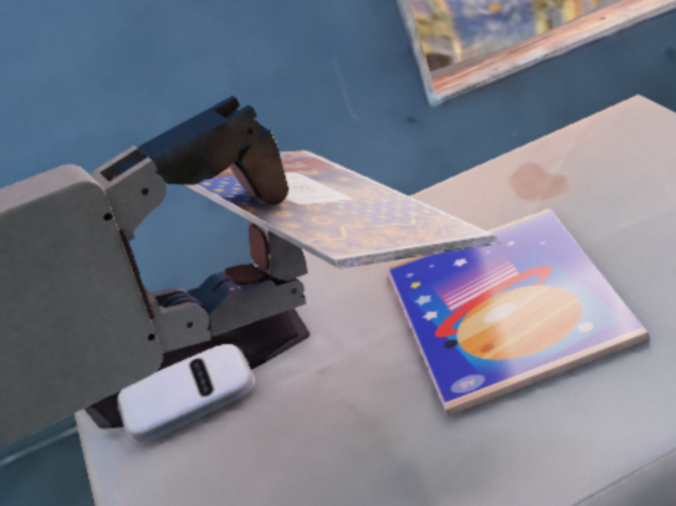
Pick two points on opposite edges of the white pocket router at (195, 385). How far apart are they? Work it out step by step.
Physical size ≈ 10.8 cm
Endpoints: (122, 421), (247, 361)
Apparent size = √((247 - 122)² + (421 - 361)²) = 139 px
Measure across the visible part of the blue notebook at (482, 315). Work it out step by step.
Physical size ≈ 16.3 cm
Endpoints: (416, 341), (599, 272)
Apparent size = √((599 - 416)² + (341 - 272)²) = 196 px
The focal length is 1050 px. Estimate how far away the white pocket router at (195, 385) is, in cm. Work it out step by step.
Depth = focal length · physical size / apparent size = 1050 · 10.8 / 139 = 81.6 cm
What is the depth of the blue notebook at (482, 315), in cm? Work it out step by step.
Depth = focal length · physical size / apparent size = 1050 · 16.3 / 196 = 87.3 cm
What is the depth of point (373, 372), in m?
0.845
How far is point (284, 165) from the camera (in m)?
0.855
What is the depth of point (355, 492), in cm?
73.0
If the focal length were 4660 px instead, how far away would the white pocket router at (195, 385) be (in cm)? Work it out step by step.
Depth = focal length · physical size / apparent size = 4660 · 10.8 / 139 = 362.1 cm
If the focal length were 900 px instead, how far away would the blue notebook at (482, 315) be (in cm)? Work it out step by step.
Depth = focal length · physical size / apparent size = 900 · 16.3 / 196 = 74.8 cm
